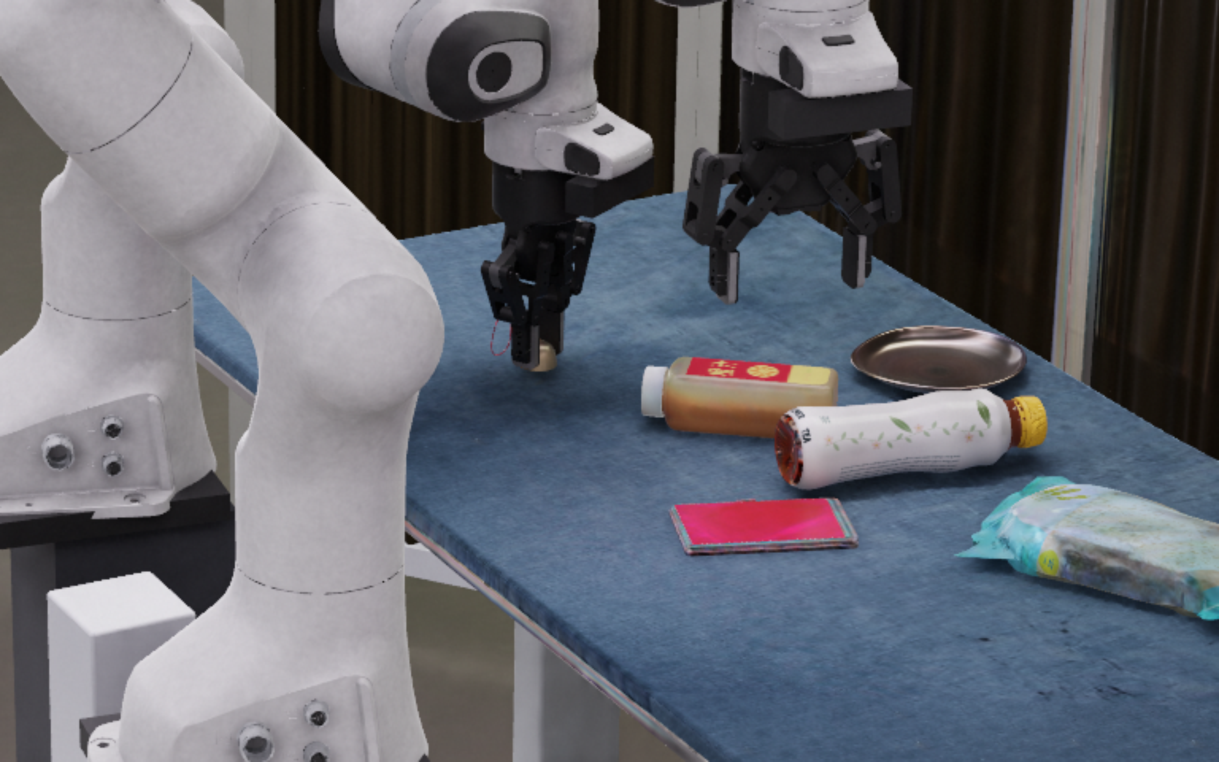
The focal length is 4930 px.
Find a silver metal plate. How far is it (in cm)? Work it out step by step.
Location: (934, 357)
Edge pixels: (850, 359), (1026, 359)
Apparent size = 1026 − 850 = 176 px
Actual size ≈ 14.1 cm
Depth = focal length × actual size ÷ apparent size = 4930 × 14.1 ÷ 176 = 395.0 cm
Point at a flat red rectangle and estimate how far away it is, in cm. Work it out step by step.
Location: (783, 531)
Edge pixels: (674, 529), (850, 521)
Apparent size = √((850 − 674)² + (529 − 521)²) = 176 px
Actual size ≈ 13.2 cm
Depth = focal length × actual size ÷ apparent size = 4930 × 13.2 ÷ 176 = 369.8 cm
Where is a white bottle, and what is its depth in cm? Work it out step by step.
Location: (821, 435)
Edge pixels: (774, 451), (1022, 423)
Apparent size = √((1022 − 774)² + (451 − 423)²) = 250 px
Actual size ≈ 19.2 cm
Depth = focal length × actual size ÷ apparent size = 4930 × 19.2 ÷ 250 = 378.6 cm
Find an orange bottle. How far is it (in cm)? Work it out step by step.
Location: (708, 404)
Edge pixels: (746, 436), (752, 362)
Apparent size = √((752 − 746)² + (436 − 362)²) = 74 px
Actual size ≈ 5.9 cm
Depth = focal length × actual size ÷ apparent size = 4930 × 5.9 ÷ 74 = 393.1 cm
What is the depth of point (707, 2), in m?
3.130
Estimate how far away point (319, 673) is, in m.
3.182
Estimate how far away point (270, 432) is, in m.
3.123
